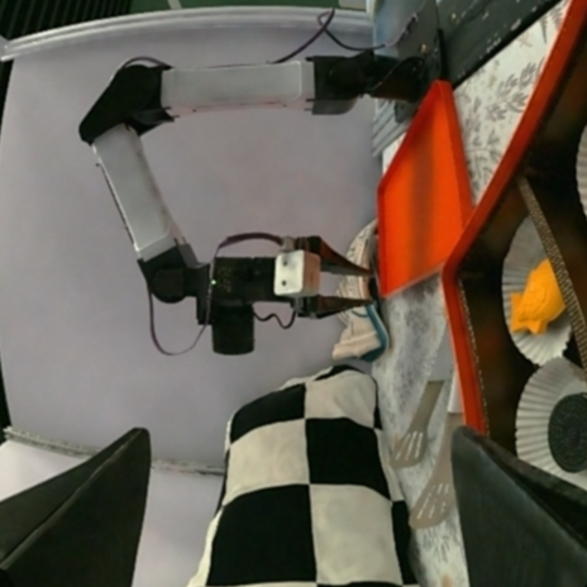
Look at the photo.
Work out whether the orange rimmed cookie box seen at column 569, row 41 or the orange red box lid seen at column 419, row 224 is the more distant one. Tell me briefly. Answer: The orange red box lid is deeper.
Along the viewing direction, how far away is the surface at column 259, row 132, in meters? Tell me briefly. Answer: That's 0.757 m.
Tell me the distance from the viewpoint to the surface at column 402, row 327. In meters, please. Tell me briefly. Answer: Maybe 0.564 m.
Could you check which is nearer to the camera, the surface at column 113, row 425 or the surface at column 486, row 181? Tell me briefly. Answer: The surface at column 486, row 181.
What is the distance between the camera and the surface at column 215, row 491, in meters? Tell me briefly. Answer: The camera is 0.790 m from the surface at column 215, row 491.
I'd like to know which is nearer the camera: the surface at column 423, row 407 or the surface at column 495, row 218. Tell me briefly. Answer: The surface at column 495, row 218, I think.
